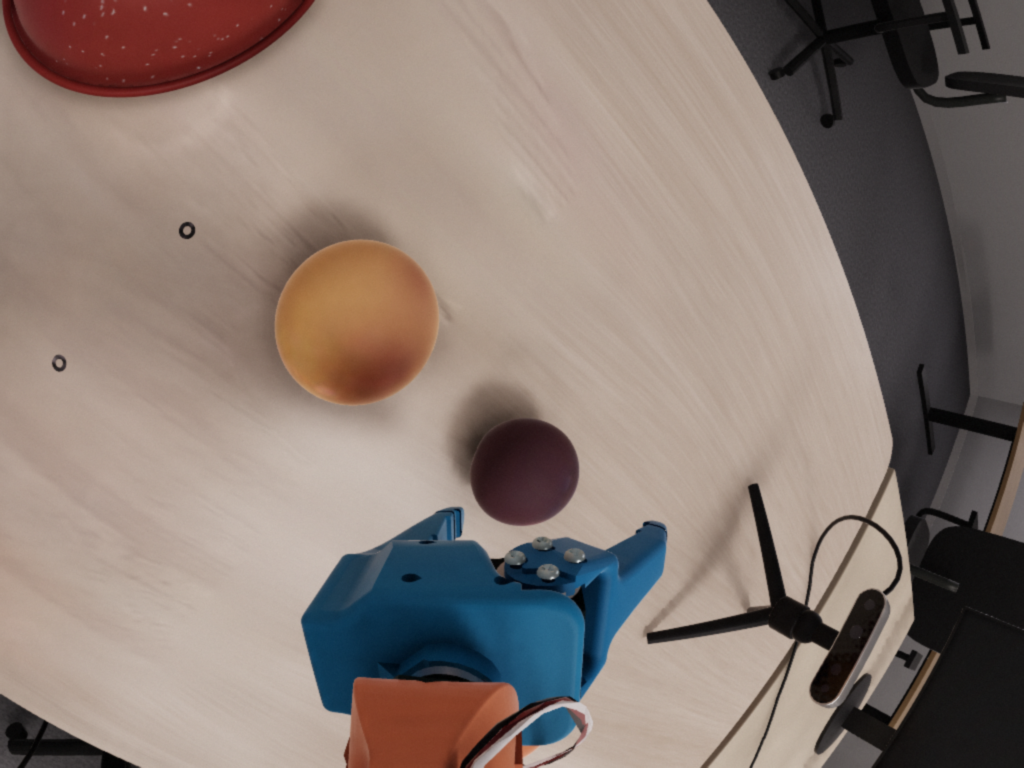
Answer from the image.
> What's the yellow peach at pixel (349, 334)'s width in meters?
0.060 meters
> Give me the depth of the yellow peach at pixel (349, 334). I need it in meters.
0.166 meters
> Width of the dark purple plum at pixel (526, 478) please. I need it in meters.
0.051 meters
